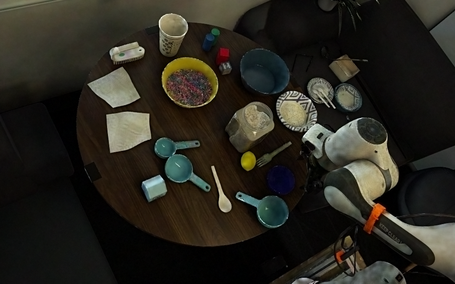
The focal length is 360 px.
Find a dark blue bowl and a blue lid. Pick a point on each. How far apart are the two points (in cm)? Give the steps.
Dark blue bowl: at (271, 68), depth ≈ 128.6 cm
Blue lid: at (276, 180), depth ≈ 112.7 cm
Gap across the image ≈ 38.0 cm
Depth gap = 128.6 − 112.7 = 15.9 cm
Straight-line distance = √(gap across the image² + depth gap²) = √(38.0² + 15.9²) = 41.2 cm
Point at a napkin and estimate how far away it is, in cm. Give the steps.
Pixel: (107, 86)
Opposite edges: (101, 97), (131, 82)
Size in the image = √((131 − 101)² + (97 − 82)²) = 34 px
Physical size ≈ 10.5 cm
Depth = focal length × physical size ÷ size in the image = 360 × 10.5 ÷ 34 = 111.2 cm
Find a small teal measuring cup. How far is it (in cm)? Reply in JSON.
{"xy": [161, 149], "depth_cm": 107.7}
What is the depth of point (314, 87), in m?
2.160
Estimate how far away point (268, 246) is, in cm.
216.8
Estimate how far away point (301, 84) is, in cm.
214.5
